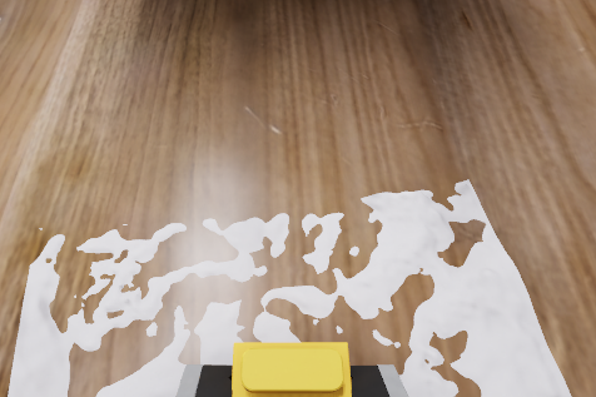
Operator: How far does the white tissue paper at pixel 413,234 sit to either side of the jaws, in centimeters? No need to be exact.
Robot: 5 centimetres to the right
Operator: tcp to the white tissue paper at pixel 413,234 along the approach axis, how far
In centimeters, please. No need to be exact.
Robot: 6 centimetres
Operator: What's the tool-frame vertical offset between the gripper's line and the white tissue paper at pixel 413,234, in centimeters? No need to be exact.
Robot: 3 centimetres up
